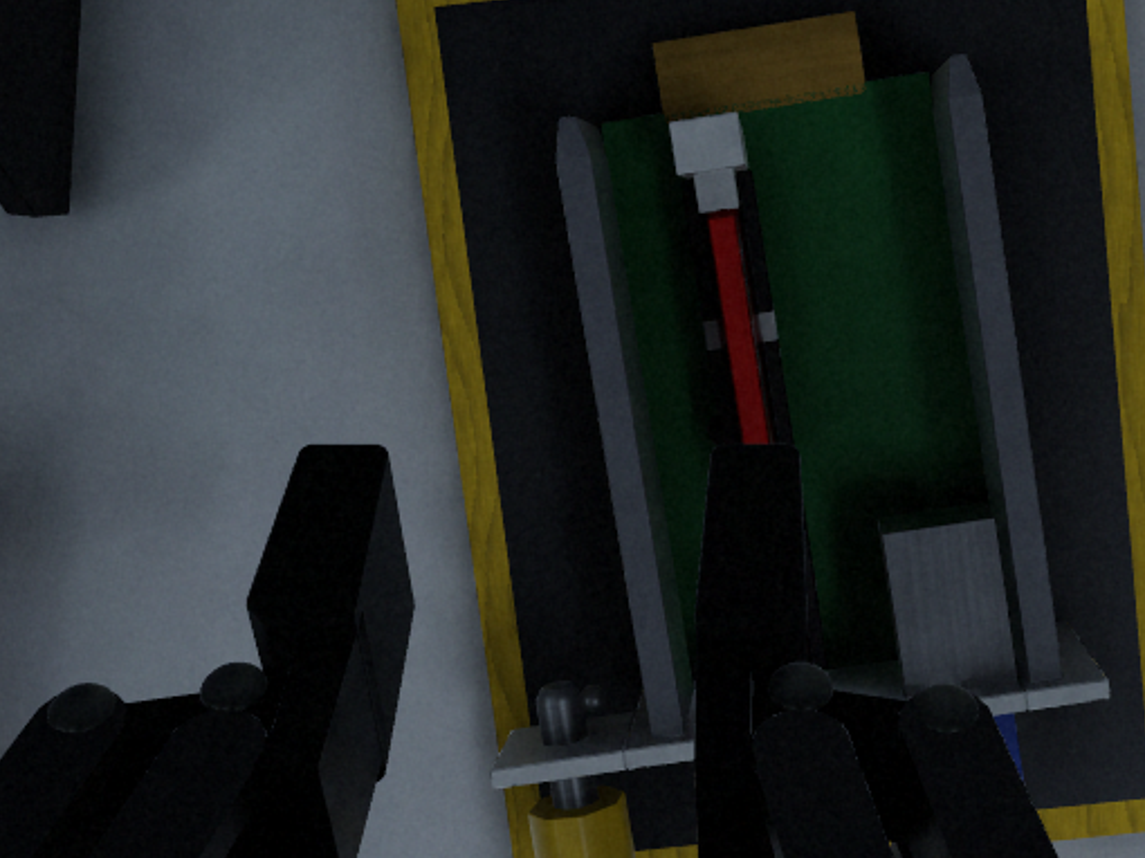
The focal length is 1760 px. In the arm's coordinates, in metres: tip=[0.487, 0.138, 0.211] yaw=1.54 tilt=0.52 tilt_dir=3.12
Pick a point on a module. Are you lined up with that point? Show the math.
Module: at (721, 245)
Going straight down, the gripper lands at: (664, 355)
Error right in the picture ≈ 0.010 m
Error up in the picture ≈ 0.018 m
Picture right, in the arm's axes = (cos(yaw), sin(yaw)) = (cos(1.54), sin(1.54)) = (0.031, 1.000)
Picture up, in the arm's axes = (-sin(yaw), cos(yaw)) = (-1.000, 0.031)
Move = error right × picture right + error up × picture up = 0.010 × (0.031, 1.000) + 0.018 × (-1.000, 0.031) = (-0.018, 0.011) m
Target = tip + move = (0.487, 0.138) + (-0.018, 0.011) = (0.469, 0.149) m
Length of the move = √((-0.018)² + 0.011²) = 0.021 m
Lined up (within 0.02 m)? 0.021 ≥ 0.02, so no
